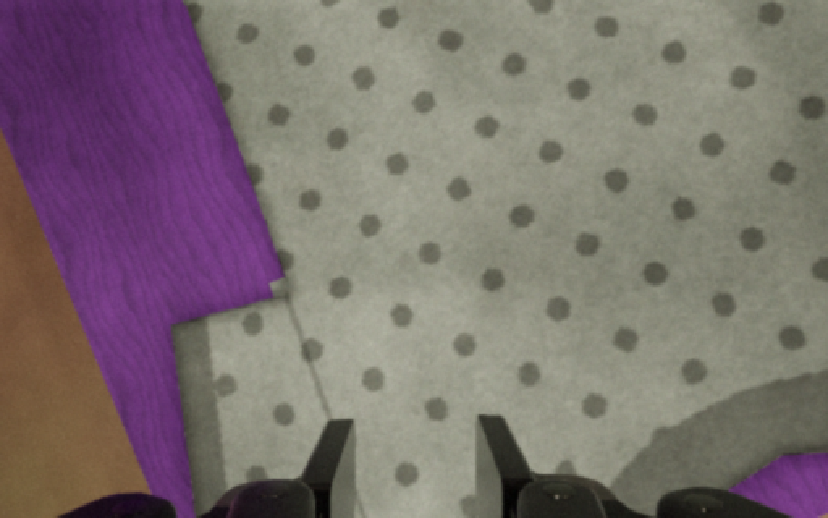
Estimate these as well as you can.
**Gripper pointing at the spot at pixel x=295, y=342 with under 2.5 centimeters of offset from its axis? (yes/no)**
No.

**whats the distance to the spot at pixel x=220, y=174 from the gripper fingers
I need it in cm.**
15.3

**Estimate the straight-line distance from the gripper tips to the spot at pixel x=553, y=471. I need it in cm.**
9.5

